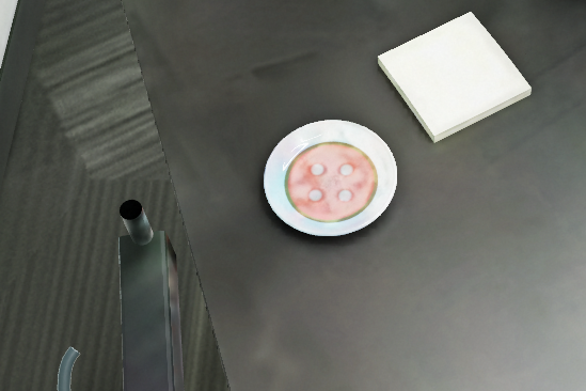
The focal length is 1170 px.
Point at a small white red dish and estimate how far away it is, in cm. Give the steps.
Pixel: (353, 176)
Edge pixels: (263, 177), (396, 177)
Span in pixels = 396 − 263 = 133 px
Real span ≈ 8.8 cm
Distance from the camera = focal length × real span / span in pixels = 1170 × 8.8 / 133 = 77.4 cm
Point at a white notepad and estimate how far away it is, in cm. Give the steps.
Pixel: (446, 66)
Edge pixels: (404, 100), (503, 51)
Span in pixels = √((503 − 404)² + (100 − 51)²) = 110 px
Real span ≈ 7.9 cm
Distance from the camera = focal length × real span / span in pixels = 1170 × 7.9 / 110 = 84.0 cm
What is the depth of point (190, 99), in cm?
82.9
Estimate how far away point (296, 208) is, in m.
0.768
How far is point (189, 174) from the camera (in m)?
0.795
